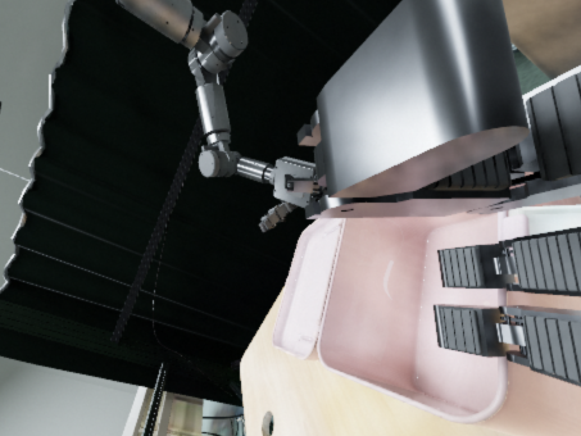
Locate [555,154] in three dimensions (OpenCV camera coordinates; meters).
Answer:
(0.056, -0.012, 0.068)

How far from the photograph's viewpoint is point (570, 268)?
107 millimetres

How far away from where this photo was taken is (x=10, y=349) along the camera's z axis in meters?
0.916

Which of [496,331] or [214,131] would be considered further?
[214,131]

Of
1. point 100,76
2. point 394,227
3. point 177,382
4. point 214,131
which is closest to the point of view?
point 394,227

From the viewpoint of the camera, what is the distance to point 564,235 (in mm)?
110

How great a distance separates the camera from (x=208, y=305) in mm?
1448

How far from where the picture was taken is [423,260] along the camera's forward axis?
355 mm

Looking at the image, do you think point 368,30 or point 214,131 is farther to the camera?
point 368,30

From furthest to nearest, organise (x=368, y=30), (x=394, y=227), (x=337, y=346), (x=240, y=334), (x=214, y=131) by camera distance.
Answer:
(x=240, y=334) → (x=368, y=30) → (x=214, y=131) → (x=394, y=227) → (x=337, y=346)

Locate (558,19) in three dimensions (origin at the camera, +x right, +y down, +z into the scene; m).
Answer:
(0.183, -0.137, 0.238)

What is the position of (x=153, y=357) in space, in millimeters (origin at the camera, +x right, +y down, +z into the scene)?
(-751, 754, 1118)

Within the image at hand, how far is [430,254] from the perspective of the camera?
356 mm

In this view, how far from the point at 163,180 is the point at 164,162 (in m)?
0.103

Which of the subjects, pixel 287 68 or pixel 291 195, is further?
pixel 287 68

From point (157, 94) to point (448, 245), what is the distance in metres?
1.423

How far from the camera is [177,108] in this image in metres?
1.282

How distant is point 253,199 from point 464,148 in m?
1.513

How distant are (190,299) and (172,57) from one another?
4.294ft

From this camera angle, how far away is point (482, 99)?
0.036 meters

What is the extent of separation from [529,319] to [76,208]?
64.80 inches

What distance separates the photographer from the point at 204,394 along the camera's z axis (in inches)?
52.17

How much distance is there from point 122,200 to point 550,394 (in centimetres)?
150.0
